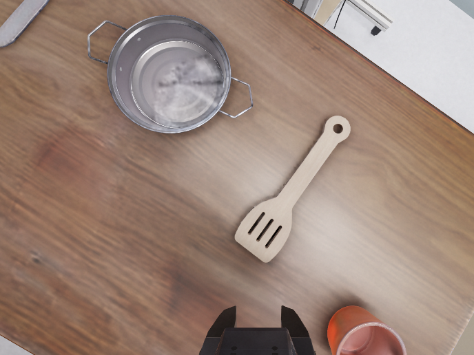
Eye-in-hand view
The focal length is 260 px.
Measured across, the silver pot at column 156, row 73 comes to 10.1 centimetres.
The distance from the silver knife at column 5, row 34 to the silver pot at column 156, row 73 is 13.2 centimetres.
